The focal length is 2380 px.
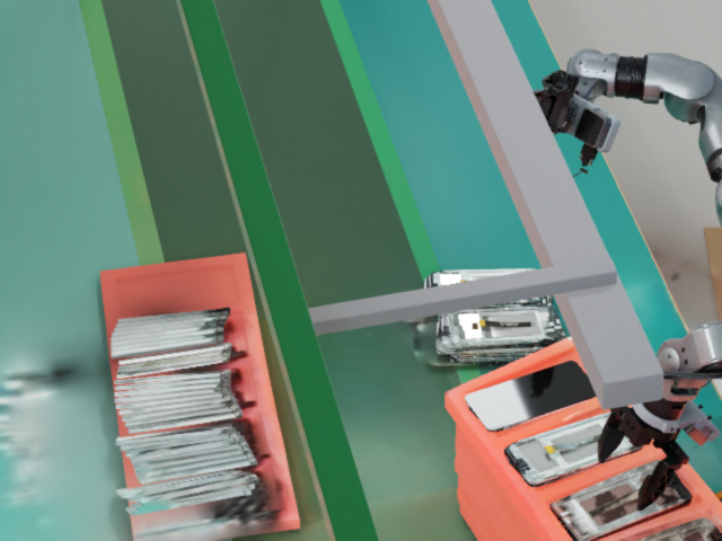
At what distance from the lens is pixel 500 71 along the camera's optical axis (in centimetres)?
218.1

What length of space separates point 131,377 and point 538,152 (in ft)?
4.35

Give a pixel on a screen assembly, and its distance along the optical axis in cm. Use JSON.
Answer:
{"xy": [570, 387], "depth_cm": 296.2}

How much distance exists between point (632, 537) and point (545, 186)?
823mm

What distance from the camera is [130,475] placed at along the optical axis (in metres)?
3.15

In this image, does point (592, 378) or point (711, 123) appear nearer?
point (592, 378)

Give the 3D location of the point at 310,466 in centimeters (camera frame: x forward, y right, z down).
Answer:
(177.1, -3.7, 14.6)

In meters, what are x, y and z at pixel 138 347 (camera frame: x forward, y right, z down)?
(3.284, -0.308, 0.107)

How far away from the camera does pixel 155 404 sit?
3.20 metres

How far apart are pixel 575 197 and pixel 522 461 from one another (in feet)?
2.84

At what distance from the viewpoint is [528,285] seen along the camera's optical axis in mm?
1934

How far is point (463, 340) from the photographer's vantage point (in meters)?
3.30

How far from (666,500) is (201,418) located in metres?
0.69

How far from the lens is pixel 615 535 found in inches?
108.96

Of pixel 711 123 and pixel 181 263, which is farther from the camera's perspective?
pixel 181 263

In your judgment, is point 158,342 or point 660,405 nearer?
point 660,405

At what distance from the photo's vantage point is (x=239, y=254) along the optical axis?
3483 mm

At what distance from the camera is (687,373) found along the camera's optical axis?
8.722 ft
